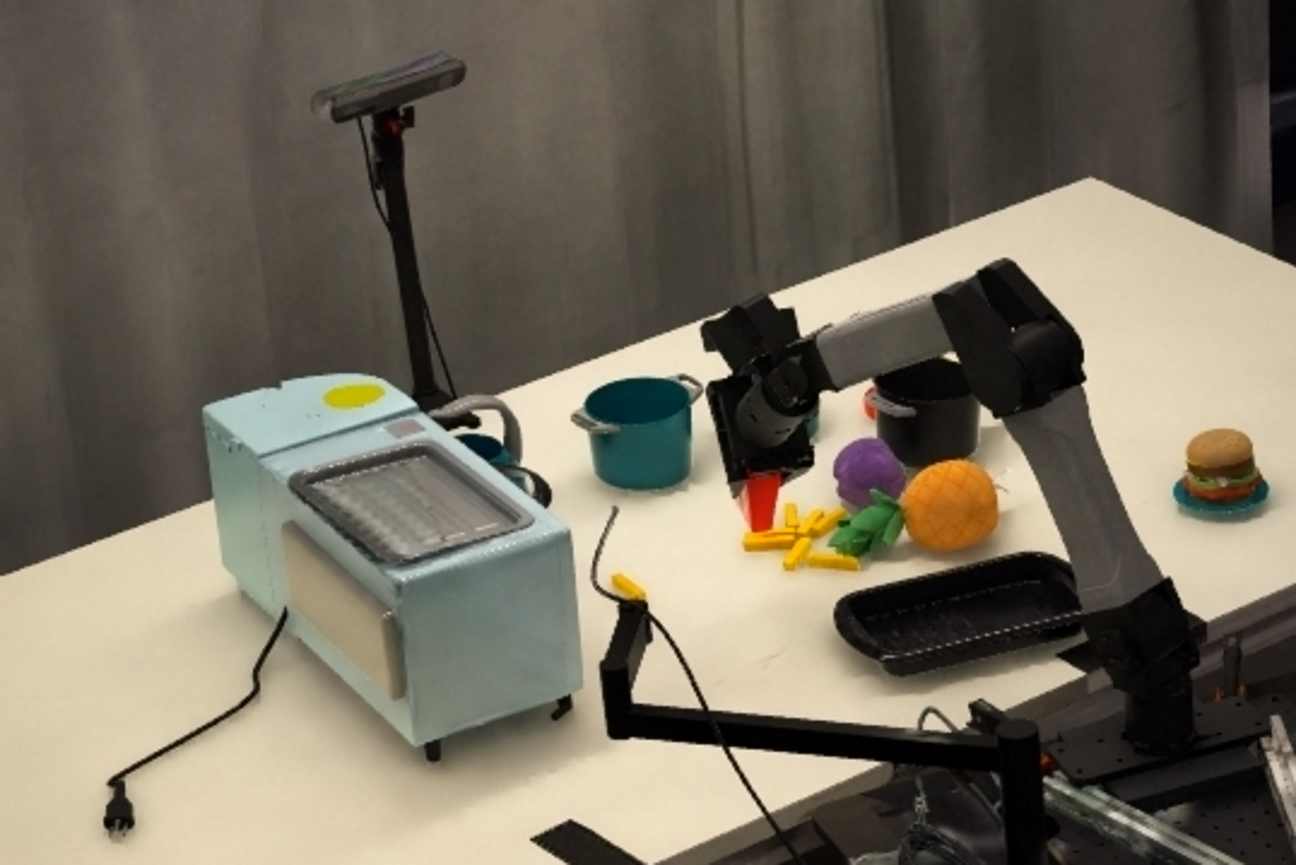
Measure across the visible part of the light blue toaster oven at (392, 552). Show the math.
Real span: about 25.6 cm
Edge pixels: (306, 645), (480, 458)
Span in pixels = sqrt((480 - 306)^2 + (645 - 458)^2) = 255 px
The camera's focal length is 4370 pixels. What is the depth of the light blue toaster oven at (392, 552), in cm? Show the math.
Depth = focal length * real span / span in pixels = 4370 * 25.6 / 255 = 438.7 cm
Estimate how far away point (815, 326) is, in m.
4.92
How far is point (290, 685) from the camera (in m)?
4.27
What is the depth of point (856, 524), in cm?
440.1
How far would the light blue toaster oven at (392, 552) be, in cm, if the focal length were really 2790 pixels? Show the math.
Depth = focal length * real span / span in pixels = 2790 * 25.6 / 255 = 280.1 cm
